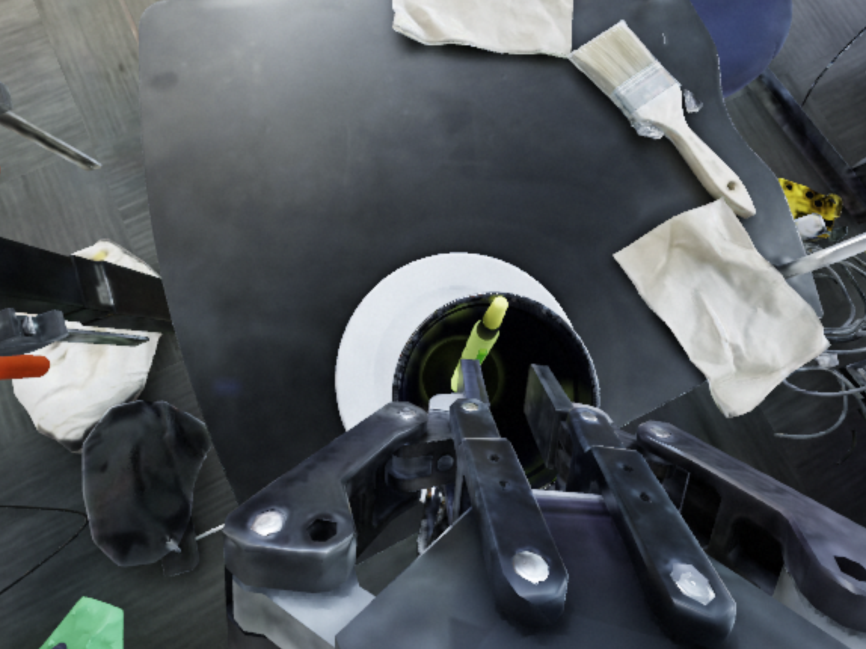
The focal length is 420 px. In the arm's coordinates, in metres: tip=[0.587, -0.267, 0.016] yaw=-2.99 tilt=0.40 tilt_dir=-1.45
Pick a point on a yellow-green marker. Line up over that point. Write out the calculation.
Yellow-green marker: pixel (492, 319)
Going straight down, the gripper lands at: (471, 374)
Offset right in the picture ≈ -0.003 m
Offset up in the picture ≈ 0.027 m
Picture right, in the arm's axes = (cos(yaw), sin(yaw)) = (cos(-2.99), sin(-2.99)) = (-0.989, -0.151)
Picture up, in the arm's axes = (-sin(yaw), cos(yaw)) = (0.151, -0.989)
Move = offset right · picture right + offset up · picture up = -0.003 · (-0.989, -0.151) + 0.027 · (0.151, -0.989) = (0.007, -0.026) m
Goal = tip + move = (0.587, -0.267) + (0.007, -0.026) = (0.594, -0.293) m
Distance to move = √(0.007² + (-0.026)²) = 0.027 m
Lined up before the move (within 0.02 m)? 0.027 ≥ 0.02, so no
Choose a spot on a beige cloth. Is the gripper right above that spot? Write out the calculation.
Beige cloth: pixel (749, 301)
Going straight down, the gripper lands at: (471, 374)
Offset right in the picture ≈ 0.236 m
Offset up in the picture ≈ 0.074 m
Picture right, in the arm's axes = (cos(yaw), sin(yaw)) = (cos(-2.99), sin(-2.99)) = (-0.989, -0.151)
Picture up, in the arm's axes = (-sin(yaw), cos(yaw)) = (0.151, -0.989)
Move = offset right · picture right + offset up · picture up = 0.236 · (-0.989, -0.151) + 0.074 · (0.151, -0.989) = (-0.222, -0.109) m
Goal = tip + move = (0.587, -0.267) + (-0.222, -0.109) = (0.365, -0.376) m
Distance to move = √((-0.222)² + (-0.109)²) = 0.247 m
Lined up (within 0.02 m)? 0.247 ≥ 0.02, so no
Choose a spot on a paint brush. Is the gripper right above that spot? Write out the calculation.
Paint brush: pixel (617, 74)
Going straight down, the gripper lands at: (471, 374)
Offset right in the picture ≈ 0.120 m
Offset up in the picture ≈ 0.263 m
Picture right, in the arm's axes = (cos(yaw), sin(yaw)) = (cos(-2.99), sin(-2.99)) = (-0.989, -0.151)
Picture up, in the arm's axes = (-sin(yaw), cos(yaw)) = (0.151, -0.989)
Move = offset right · picture right + offset up · picture up = 0.120 · (-0.989, -0.151) + 0.263 · (0.151, -0.989) = (-0.079, -0.278) m
Goal = tip + move = (0.587, -0.267) + (-0.079, -0.278) = (0.508, -0.545) m
Distance to move = √((-0.079)² + (-0.278)²) = 0.289 m
Lined up (within 0.02 m)? 0.289 ≥ 0.02, so no
